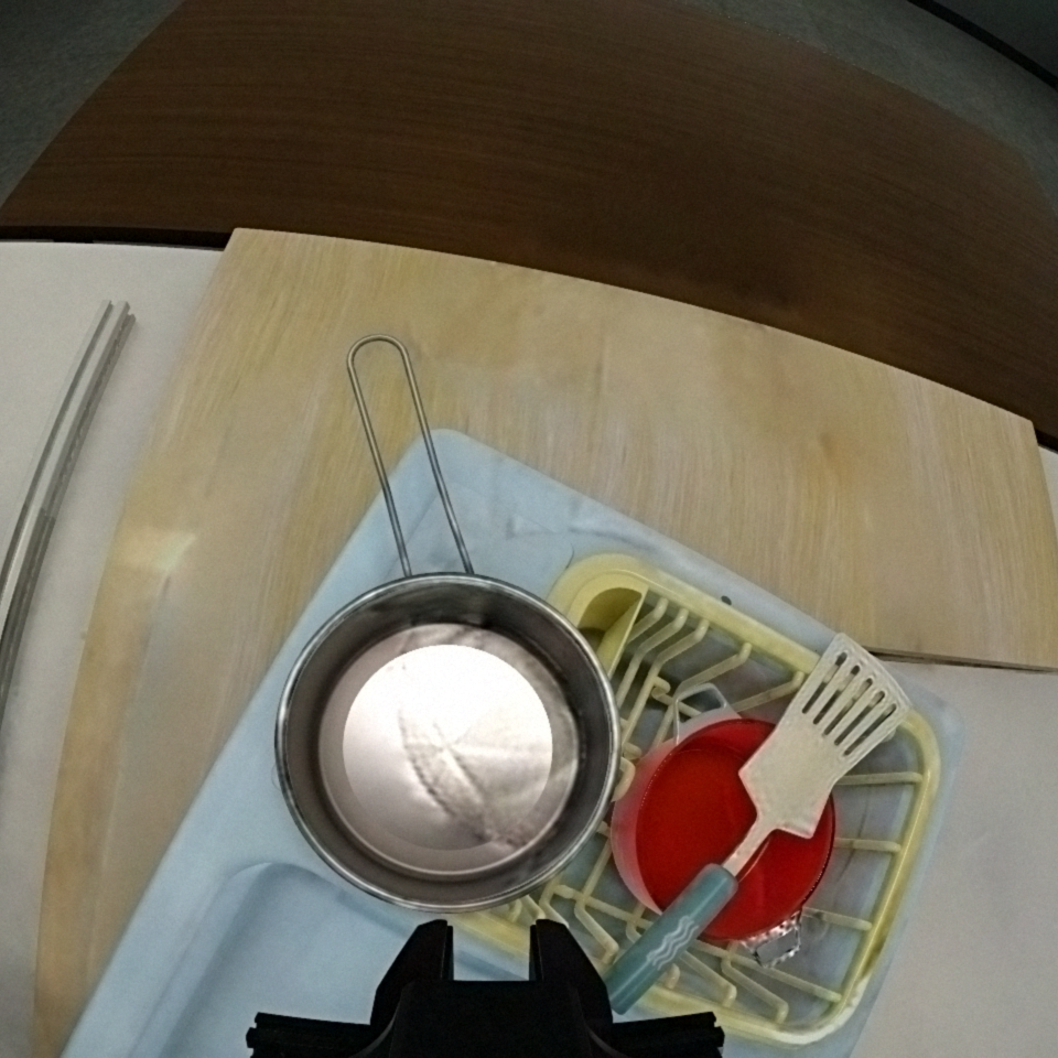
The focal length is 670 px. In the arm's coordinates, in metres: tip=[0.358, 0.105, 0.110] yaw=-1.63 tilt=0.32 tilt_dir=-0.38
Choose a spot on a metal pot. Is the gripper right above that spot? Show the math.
Metal pot: at (432, 724)
Going straight down, the gripper lands at: (471, 931)
Gap right in the image: about -0.013 m
Gap up in the image: about 0.068 m
Image right, in the arm's axes = (cos(yaw), sin(yaw)) = (cos(-1.63), sin(-1.63)) = (-0.059, -0.998)
Image up, in the arm's axes = (-sin(yaw), cos(yaw)) = (0.998, -0.059)
Move = gap right * image right + gap up * image up = -0.013 * (-0.059, -0.998) + 0.068 * (0.998, -0.059) = (0.069, 0.009) m
Goal = tip + move = (0.358, 0.105) + (0.069, 0.009) = (0.427, 0.114) m
Length of the move = sqrt(0.069^2 + 0.009^2) = 0.070 m
Lined up (within 0.02 m)? 0.070 >= 0.02, so no
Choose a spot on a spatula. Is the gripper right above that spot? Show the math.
Spatula: at (799, 752)
Going straight down, the gripper lands at: (471, 931)
Gap right in the image: about 0.120 m
Gap up in the image: about 0.054 m
Image right, in the arm's axes = (cos(yaw), sin(yaw)) = (cos(-1.63), sin(-1.63)) = (-0.059, -0.998)
Image up, in the arm's axes = (-sin(yaw), cos(yaw)) = (0.998, -0.059)
Move = gap right * image right + gap up * image up = 0.120 * (-0.059, -0.998) + 0.054 * (0.998, -0.059) = (0.047, -0.123) m
Goal = tip + move = (0.358, 0.105) + (0.047, -0.123) = (0.405, -0.018) m
Length of the move = sqrt(0.047^2 + (-0.123)^2) = 0.132 m
Lined up (within 0.02 m)? 0.132 >= 0.02, so no
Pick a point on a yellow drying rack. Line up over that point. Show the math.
Yellow drying rack: at (596, 591)
Going straight down, the gripper lands at: (471, 931)
Gap right in the image: about 0.043 m
Gap up in the image: about 0.116 m
Image right, in the arm's axes = (cos(yaw), sin(yaw)) = (cos(-1.63), sin(-1.63)) = (-0.059, -0.998)
Image up, in the arm's axes = (-sin(yaw), cos(yaw)) = (0.998, -0.059)
Move = gap right * image right + gap up * image up = 0.043 * (-0.059, -0.998) + 0.116 * (0.998, -0.059) = (0.113, -0.050) m
Goal = tip + move = (0.358, 0.105) + (0.113, -0.050) = (0.471, 0.055) m
Length of the move = sqrt(0.113^2 + (-0.050)^2) = 0.124 m
Lined up before the move (within 0.02 m)? 0.124 >= 0.02, so no
